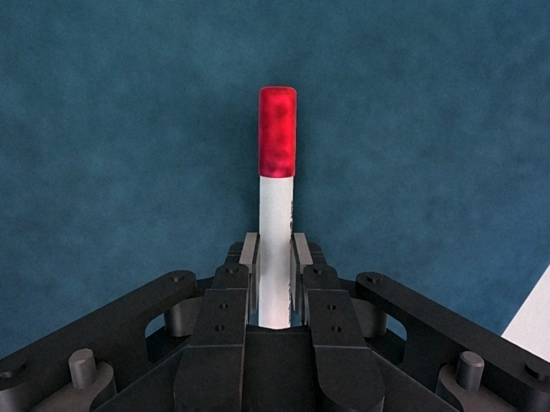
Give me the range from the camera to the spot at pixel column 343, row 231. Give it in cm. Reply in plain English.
Measured from the camera, the spot at pixel column 343, row 231 is 17.4 centimetres away.
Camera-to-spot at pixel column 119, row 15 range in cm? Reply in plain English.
The camera's distance to the spot at pixel column 119, row 15 comes out to 14.6 centimetres.
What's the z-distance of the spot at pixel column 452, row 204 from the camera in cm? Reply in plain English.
The camera depth at the spot at pixel column 452, row 204 is 17.1 centimetres.
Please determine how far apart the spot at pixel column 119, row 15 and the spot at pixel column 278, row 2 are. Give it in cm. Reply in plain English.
From the spot at pixel column 119, row 15 to the spot at pixel column 278, row 2 it is 7.2 centimetres.
